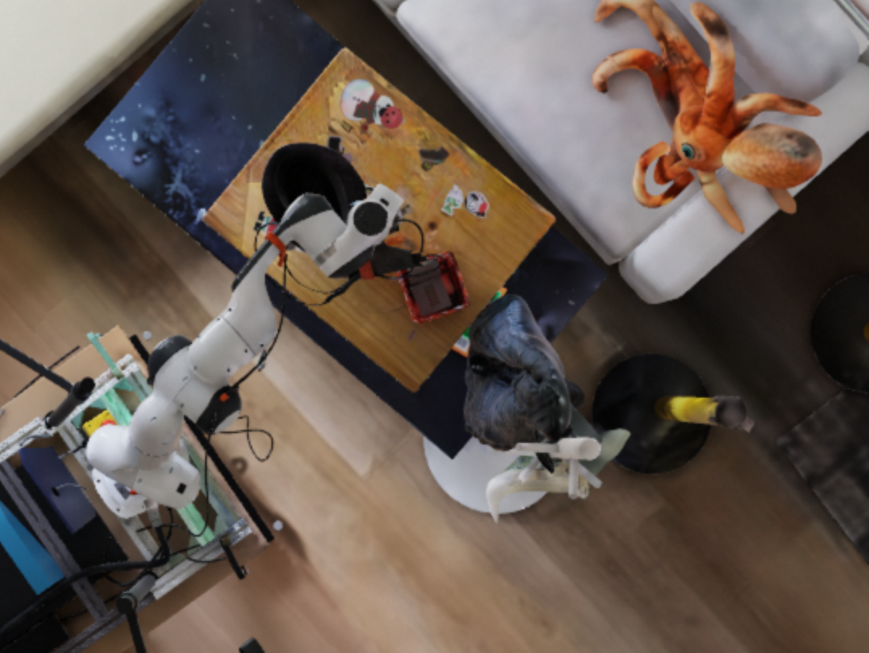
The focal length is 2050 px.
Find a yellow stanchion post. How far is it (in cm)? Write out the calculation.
Pixel: (661, 387)
Endpoints: (637, 355), (692, 458)
Size in the image = √((692 - 637)² + (458 - 355)²) = 117 px
True size ≈ 30.9 cm
Depth = focal length · true size / size in the image = 2050 · 30.9 / 117 = 541.4 cm
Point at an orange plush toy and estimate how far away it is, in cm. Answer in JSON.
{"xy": [719, 123], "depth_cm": 489.9}
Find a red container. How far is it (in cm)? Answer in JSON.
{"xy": [456, 290], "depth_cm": 454.6}
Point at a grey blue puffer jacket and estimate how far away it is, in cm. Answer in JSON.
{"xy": [532, 393], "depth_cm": 414.2}
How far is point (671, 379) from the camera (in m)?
5.437
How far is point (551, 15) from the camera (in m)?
5.120
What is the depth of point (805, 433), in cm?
546.3
